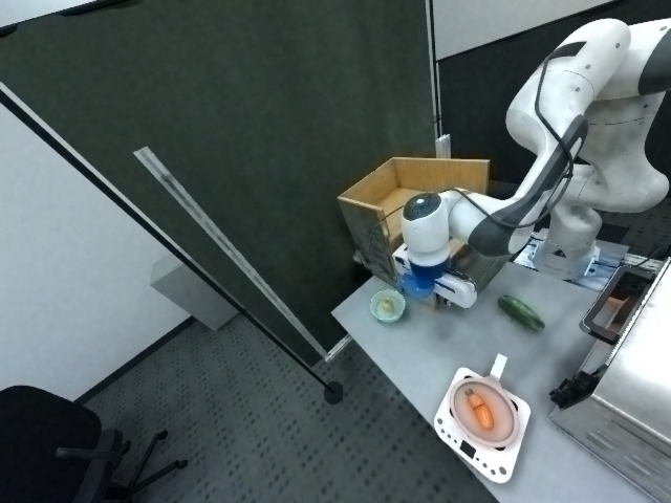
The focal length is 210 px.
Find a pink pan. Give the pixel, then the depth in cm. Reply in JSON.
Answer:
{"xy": [457, 397], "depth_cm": 54.2}

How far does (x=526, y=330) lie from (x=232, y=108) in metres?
1.065

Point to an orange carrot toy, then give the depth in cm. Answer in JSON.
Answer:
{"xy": [488, 418], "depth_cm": 47.0}

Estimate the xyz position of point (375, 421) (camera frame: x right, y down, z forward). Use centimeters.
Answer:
(24.2, 102.3, 129.1)

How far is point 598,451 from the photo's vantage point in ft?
1.350

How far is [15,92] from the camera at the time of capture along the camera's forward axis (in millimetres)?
419

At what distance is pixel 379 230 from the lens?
2.284ft

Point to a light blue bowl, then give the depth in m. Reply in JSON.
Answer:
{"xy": [379, 310], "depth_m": 0.837}

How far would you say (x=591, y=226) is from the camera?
64.5cm

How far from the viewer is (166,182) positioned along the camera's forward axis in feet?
1.464

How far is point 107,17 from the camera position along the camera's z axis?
1.460 ft

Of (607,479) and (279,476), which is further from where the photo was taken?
(279,476)

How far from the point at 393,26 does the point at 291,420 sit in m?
2.138

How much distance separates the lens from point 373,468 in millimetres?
1148

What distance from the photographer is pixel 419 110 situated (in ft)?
3.262

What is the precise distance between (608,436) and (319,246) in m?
0.876

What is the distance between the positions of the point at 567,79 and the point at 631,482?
0.720 m

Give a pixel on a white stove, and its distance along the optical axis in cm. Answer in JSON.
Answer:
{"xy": [503, 463], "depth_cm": 44.3}

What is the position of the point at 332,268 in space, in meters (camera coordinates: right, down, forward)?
(-0.013, 0.086, 1.064)

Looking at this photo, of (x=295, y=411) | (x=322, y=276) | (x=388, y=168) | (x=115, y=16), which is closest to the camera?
(x=115, y=16)

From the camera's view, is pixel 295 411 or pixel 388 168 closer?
pixel 388 168
